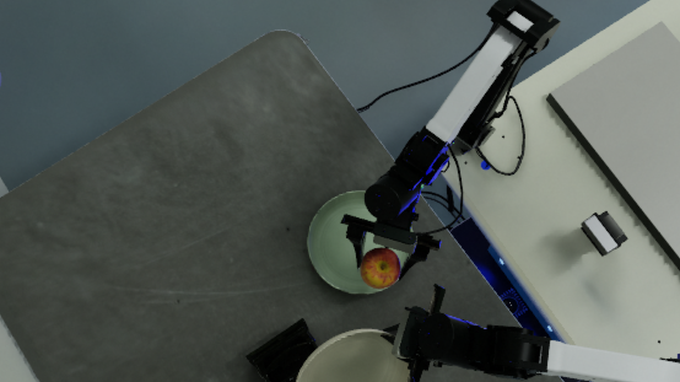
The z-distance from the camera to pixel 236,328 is 1.49 m.
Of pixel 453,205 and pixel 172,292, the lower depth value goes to pixel 172,292.
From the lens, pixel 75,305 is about 1.51 m away.
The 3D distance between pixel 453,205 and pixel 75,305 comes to 1.16 m.
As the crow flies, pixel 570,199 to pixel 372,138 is 0.39 m.
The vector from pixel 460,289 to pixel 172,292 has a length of 0.53 m.
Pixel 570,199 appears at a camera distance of 1.55 m.
